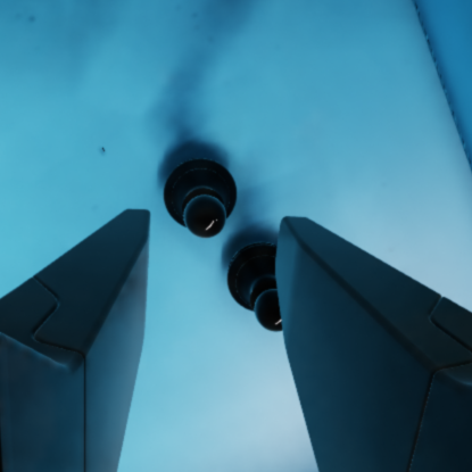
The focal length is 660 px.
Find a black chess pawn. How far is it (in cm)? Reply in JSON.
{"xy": [187, 189], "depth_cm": 13.7}
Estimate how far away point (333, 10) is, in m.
0.14
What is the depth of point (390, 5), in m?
0.14
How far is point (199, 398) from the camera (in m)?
0.16
